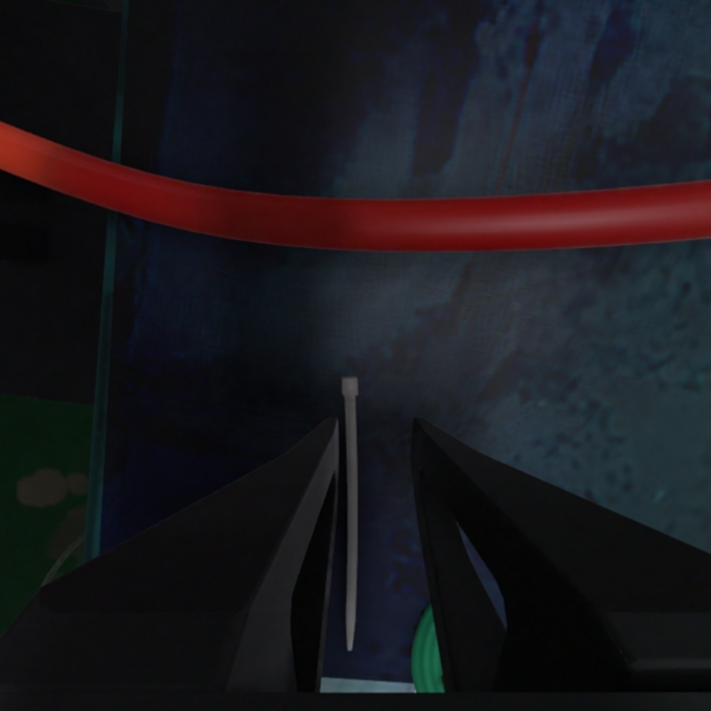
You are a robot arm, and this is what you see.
Query: Which of the spot at [617, 349] and the white cable tie at pixel [352, 469] is closer to the fingertips of the robot arm?
a) the white cable tie at pixel [352, 469]
b) the spot at [617, 349]
Result: a
Query: Before approaching the spot at [573, 452], how far must I move horizontally and vertically to be lined up?
a) right by 0.07 metres, then down by 0.02 metres
b) left by 0.07 metres, then down by 0.02 metres
Result: a
